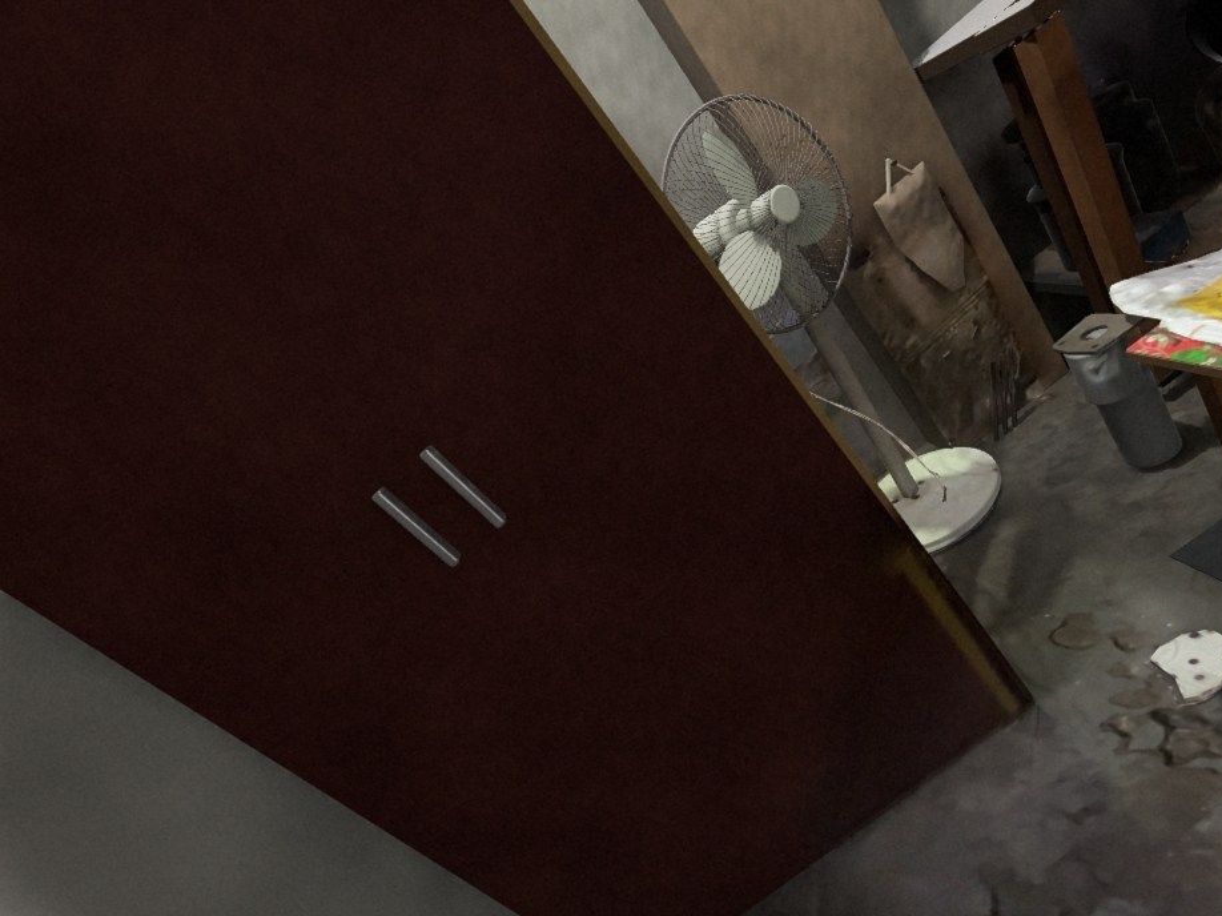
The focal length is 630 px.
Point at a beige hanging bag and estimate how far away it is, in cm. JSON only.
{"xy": [917, 197], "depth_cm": 141.5}
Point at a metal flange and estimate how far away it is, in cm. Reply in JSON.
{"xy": [1125, 322], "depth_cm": 113.4}
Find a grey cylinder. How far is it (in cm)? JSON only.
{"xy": [1156, 432], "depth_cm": 123.8}
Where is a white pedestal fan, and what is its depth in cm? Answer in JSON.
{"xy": [935, 521], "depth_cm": 153.7}
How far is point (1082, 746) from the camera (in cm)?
98.7
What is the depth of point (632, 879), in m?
1.08
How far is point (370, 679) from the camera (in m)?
0.87
